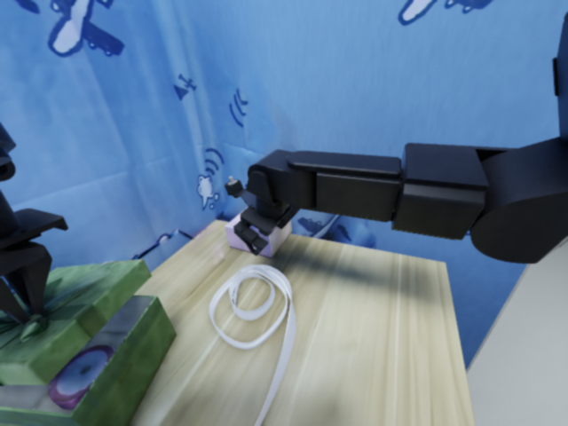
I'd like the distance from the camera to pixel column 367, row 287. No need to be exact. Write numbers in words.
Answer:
forty-four centimetres
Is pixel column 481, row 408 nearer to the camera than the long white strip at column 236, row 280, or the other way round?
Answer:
the long white strip at column 236, row 280
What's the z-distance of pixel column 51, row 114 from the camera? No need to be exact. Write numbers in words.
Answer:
thirty-five centimetres
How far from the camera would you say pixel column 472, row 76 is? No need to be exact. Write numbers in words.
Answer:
thirty-five centimetres
